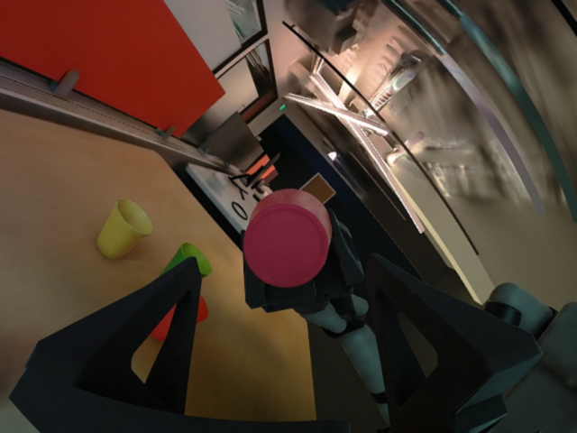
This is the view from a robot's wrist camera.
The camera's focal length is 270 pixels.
Q1. Of the two, the yellow plastic cup near (130, 216) and the pinkish-red plastic cup near (303, 229), which one is farther back?
A1. The yellow plastic cup.

Q2. Of the spot at pixel (380, 294) and the spot at pixel (247, 334), which lies nearer to the camera?
A2. The spot at pixel (380, 294).

Q3. Work out whether the spot at pixel (196, 348) or the spot at pixel (296, 219) is the more distant one.
A3. The spot at pixel (196, 348).

Q4. The spot at pixel (273, 320) is it farther from camera than the spot at pixel (229, 331)? (yes/no)
A4. Yes.

Q5. Please tell me the depth of the spot at pixel (168, 212) as seen from the camera. Measure in m.
A5. About 0.720 m.

